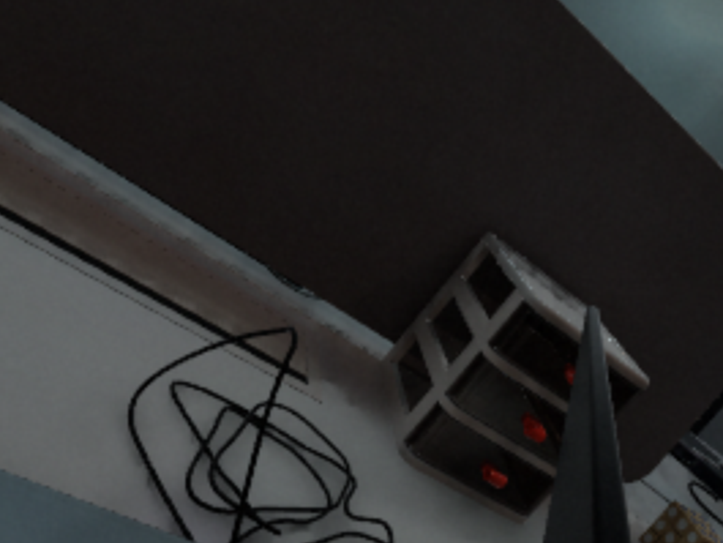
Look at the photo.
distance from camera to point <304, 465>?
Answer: approximately 49.4 centimeters
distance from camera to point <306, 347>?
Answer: approximately 65.6 centimeters
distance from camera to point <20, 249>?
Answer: approximately 51.9 centimeters
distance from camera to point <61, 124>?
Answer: approximately 65.2 centimeters
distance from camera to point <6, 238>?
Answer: approximately 52.1 centimeters
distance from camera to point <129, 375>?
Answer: approximately 46.9 centimeters
